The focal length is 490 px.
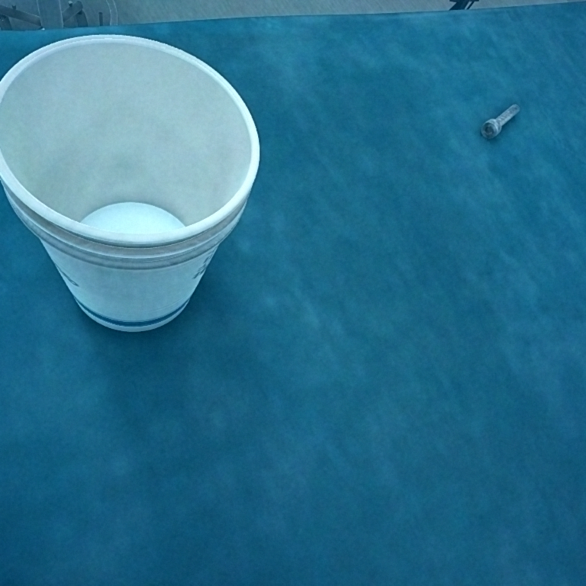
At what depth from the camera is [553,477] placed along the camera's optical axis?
0.24 meters

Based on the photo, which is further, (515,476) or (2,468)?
(515,476)

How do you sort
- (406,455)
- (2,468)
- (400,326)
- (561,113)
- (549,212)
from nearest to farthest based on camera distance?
1. (2,468)
2. (406,455)
3. (400,326)
4. (549,212)
5. (561,113)

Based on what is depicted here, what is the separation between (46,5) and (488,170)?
1.11 meters

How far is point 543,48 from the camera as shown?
15.67 inches

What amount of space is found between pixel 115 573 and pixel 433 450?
14.2 centimetres

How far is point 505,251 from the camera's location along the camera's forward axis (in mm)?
293

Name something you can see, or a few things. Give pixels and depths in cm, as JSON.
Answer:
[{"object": "silver metal bolt", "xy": [488, 127], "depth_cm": 32.9}]

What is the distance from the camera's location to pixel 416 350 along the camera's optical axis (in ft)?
0.81

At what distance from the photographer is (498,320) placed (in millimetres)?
270

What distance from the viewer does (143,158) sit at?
191 mm

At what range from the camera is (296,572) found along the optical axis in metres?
0.19

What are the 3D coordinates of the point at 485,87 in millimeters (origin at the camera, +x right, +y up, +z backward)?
(140, 149, -354)

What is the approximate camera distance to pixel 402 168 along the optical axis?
0.30 meters

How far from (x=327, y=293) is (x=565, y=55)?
325mm

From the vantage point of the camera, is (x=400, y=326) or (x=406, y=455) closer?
(x=406, y=455)

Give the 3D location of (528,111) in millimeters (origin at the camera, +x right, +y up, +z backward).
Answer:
(172, 132, -357)

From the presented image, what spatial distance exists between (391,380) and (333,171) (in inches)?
4.83
